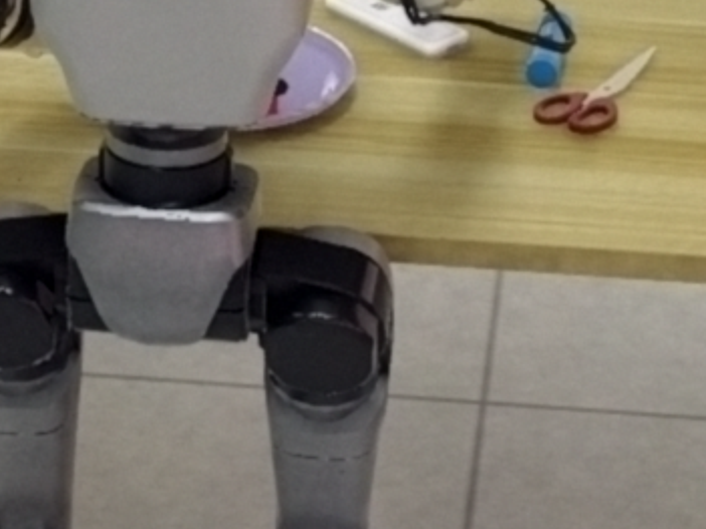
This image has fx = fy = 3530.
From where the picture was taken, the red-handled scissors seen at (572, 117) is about 2.77 meters away.
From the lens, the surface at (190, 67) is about 2.40 meters away.
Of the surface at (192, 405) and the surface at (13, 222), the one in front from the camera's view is the surface at (13, 222).
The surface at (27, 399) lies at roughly 2.63 meters from the camera.
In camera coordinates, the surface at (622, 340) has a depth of 3.92 meters.
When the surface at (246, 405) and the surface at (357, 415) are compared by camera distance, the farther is the surface at (246, 405).
